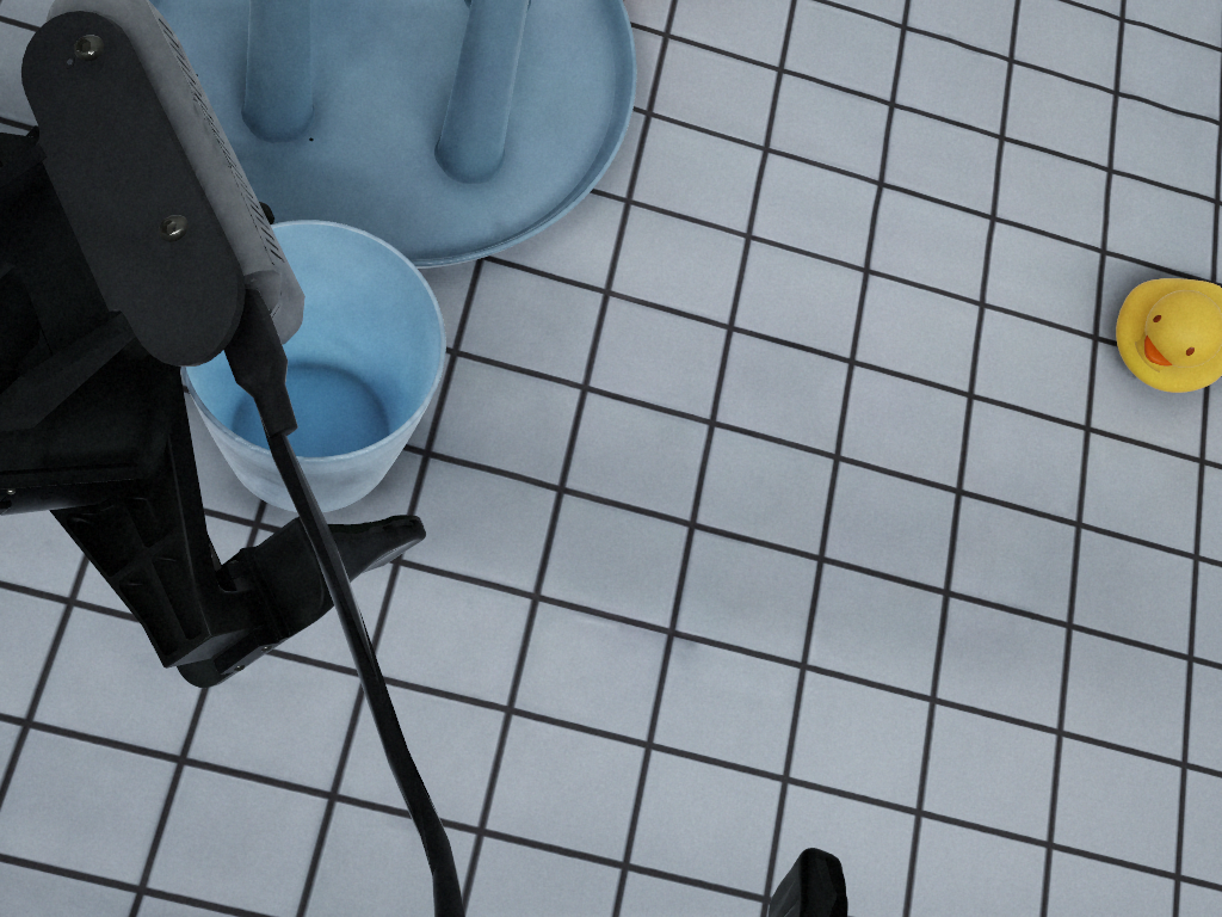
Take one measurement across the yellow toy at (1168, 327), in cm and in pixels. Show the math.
Actual size ≈ 4.5 cm
Opposite edges: (1168, 278), (1168, 391)
Size in pixels = 391 − 278 = 113 px
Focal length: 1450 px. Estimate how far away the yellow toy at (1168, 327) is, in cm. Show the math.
Depth = focal length × actual size ÷ size in pixels = 1450 × 4.5 ÷ 113 = 57.7 cm
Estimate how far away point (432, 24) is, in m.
0.550
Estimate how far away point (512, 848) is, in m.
0.458
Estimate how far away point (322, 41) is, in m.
0.538
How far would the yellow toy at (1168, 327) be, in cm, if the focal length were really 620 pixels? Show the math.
Depth = focal length × actual size ÷ size in pixels = 620 × 4.5 ÷ 113 = 24.7 cm
